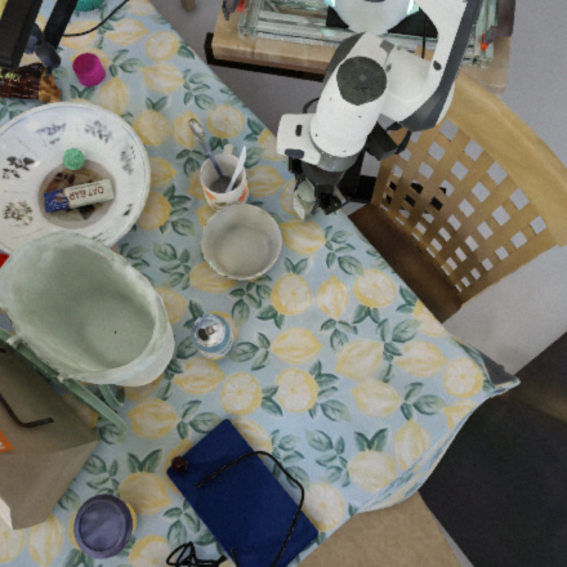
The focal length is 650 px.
Across, is the bin at (62, 331) bigger than 30 centimetres?
Answer: nope
camera to the wooden chair at (489, 111) distance pls
I need it in centimetres. Roughly is fine. Spell it out.
Answer: one hundred twelve centimetres
will need to grip the bowl at (245, 248), how wide is it
I need it in centimetres. Roughly is fine. Spell it out.
Answer: fifteen centimetres
